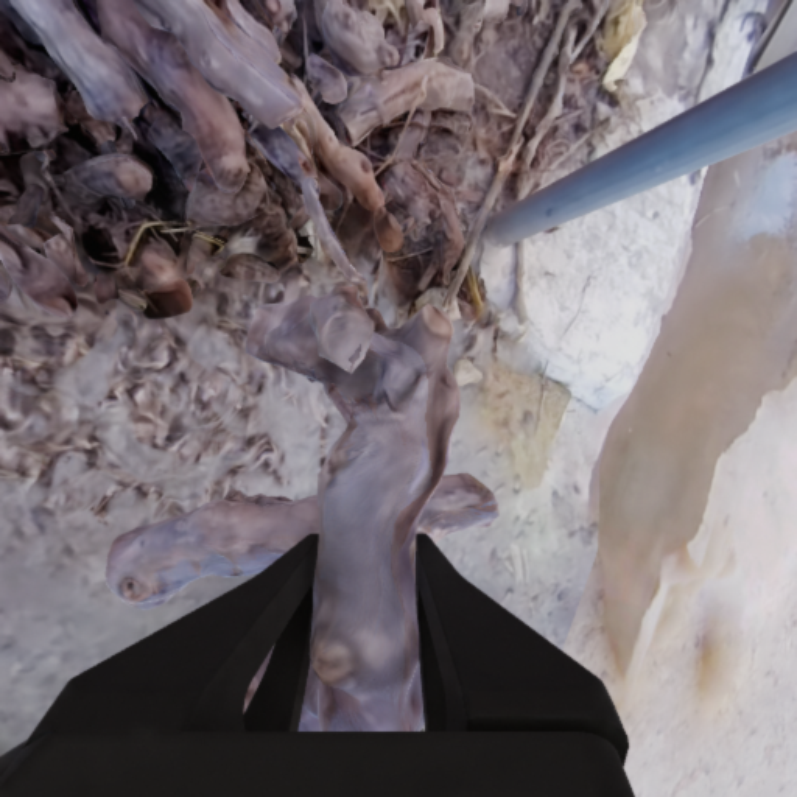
From the wrist cam's point of view, where is the grey pipe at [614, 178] relative to the gripper's aim, horizontally and vertically (cm)? Digits only. Use signs: + is left and down. (-20, -12)
How far must the jaws travel forward to reach the level of the grey pipe (cm)? Digits only. 37
